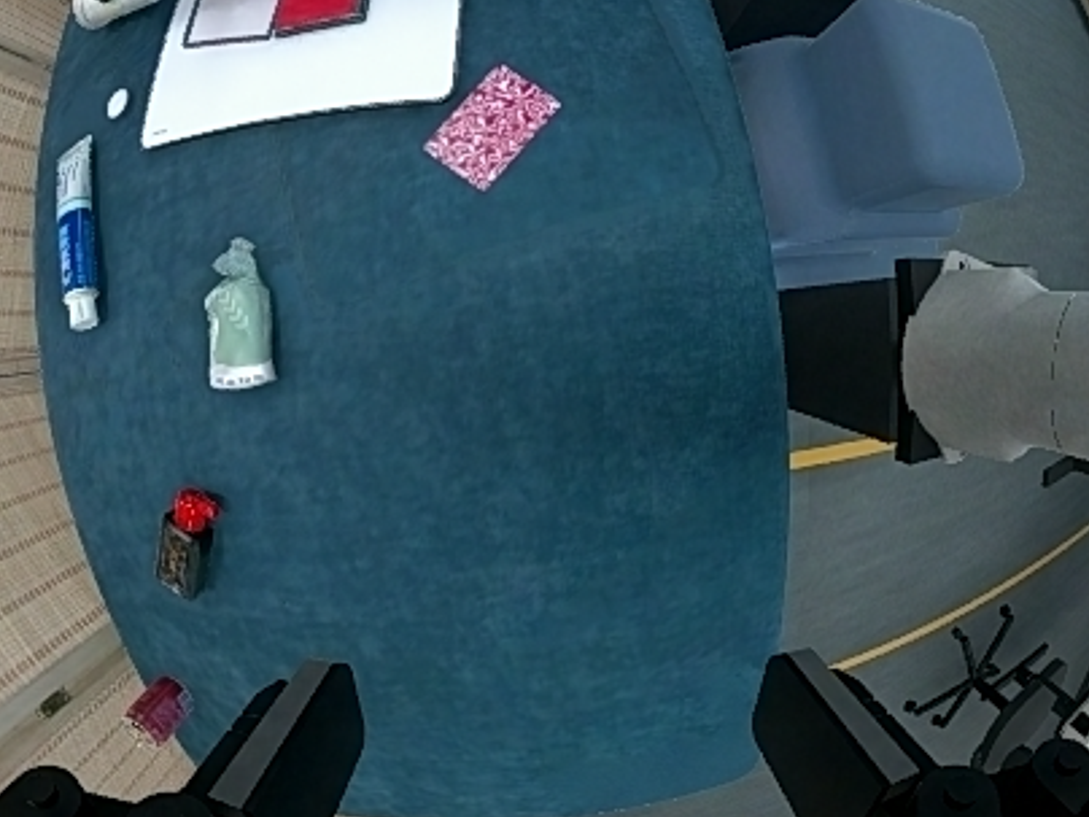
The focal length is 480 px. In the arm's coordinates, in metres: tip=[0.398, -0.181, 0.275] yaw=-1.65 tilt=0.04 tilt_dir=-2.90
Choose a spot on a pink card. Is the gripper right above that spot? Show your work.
Pink card: at (513, 119)
Where the gripper would land: (538, 422)
Offset right in the image ≈ -0.017 m
Offset up in the image ≈ 0.209 m
Image right, in the arm's axes = (cos(yaw), sin(yaw)) = (cos(-1.65), sin(-1.65)) = (-0.079, -0.997)
Image up, in the arm's axes = (-sin(yaw), cos(yaw)) = (0.997, -0.079)
Move = offset right * image right + offset up * image up = -0.017 * (-0.079, -0.997) + 0.209 * (0.997, -0.079) = (0.210, 0.000) m
Goal = tip + move = (0.398, -0.181) + (0.210, 0.000) = (0.608, -0.181) m
Length of the move = sqrt(0.210^2 + 0.000^2) = 0.210 m
Lined up (within 0.02 m)? 0.210 >= 0.02, so no
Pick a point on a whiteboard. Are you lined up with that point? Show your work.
Whiteboard: at (394, 33)
Where the gripper would land: (538, 422)
Offset right in the image ≈ -0.106 m
Offset up in the image ≈ 0.289 m
Image right, in the arm's axes = (cos(yaw), sin(yaw)) = (cos(-1.65), sin(-1.65)) = (-0.079, -0.997)
Image up, in the arm's axes = (-sin(yaw), cos(yaw)) = (0.997, -0.079)
Move = offset right * image right + offset up * image up = -0.106 * (-0.079, -0.997) + 0.289 * (0.997, -0.079) = (0.297, 0.083) m
Goal = tip + move = (0.398, -0.181) + (0.297, 0.083) = (0.695, -0.098) m
Length of the move = sqrt(0.297^2 + 0.083^2) = 0.308 m
Lined up (within 0.02 m)? 0.308 >= 0.02, so no
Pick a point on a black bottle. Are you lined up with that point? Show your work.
Black bottle: at (181, 572)
Where the gripper would land: (538, 422)
Offset right in the image ≈ -0.298 m
Offset up in the image ≈ -0.130 m
Image right, in the arm's axes = (cos(yaw), sin(yaw)) = (cos(-1.65), sin(-1.65)) = (-0.079, -0.997)
Image up, in the arm's axes = (-sin(yaw), cos(yaw)) = (0.997, -0.079)
Move = offset right * image right + offset up * image up = -0.298 * (-0.079, -0.997) + (-0.130) * (0.997, -0.079) = (-0.106, 0.307) m
Goal = tip + move = (0.398, -0.181) + (-0.106, 0.307) = (0.292, 0.126) m
Length of the move = sqrt((-0.106)^2 + 0.307^2) = 0.325 m
Lined up (within 0.02 m)? 0.325 >= 0.02, so no
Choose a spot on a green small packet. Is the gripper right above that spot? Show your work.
Green small packet: at (235, 362)
Where the gripper would land: (538, 422)
Offset right in the image ≈ -0.210 m
Offset up in the image ≈ 0.045 m
Image right, in the arm's axes = (cos(yaw), sin(yaw)) = (cos(-1.65), sin(-1.65)) = (-0.079, -0.997)
Image up, in the arm's axes = (-sin(yaw), cos(yaw)) = (0.997, -0.079)
Move = offset right * image right + offset up * image up = -0.210 * (-0.079, -0.997) + 0.045 * (0.997, -0.079) = (0.061, 0.206) m
Goal = tip + move = (0.398, -0.181) + (0.061, 0.206) = (0.459, 0.025) m
Length of the move = sqrt(0.061^2 + 0.206^2) = 0.215 m
Lined up (within 0.02 m)? 0.215 >= 0.02, so no
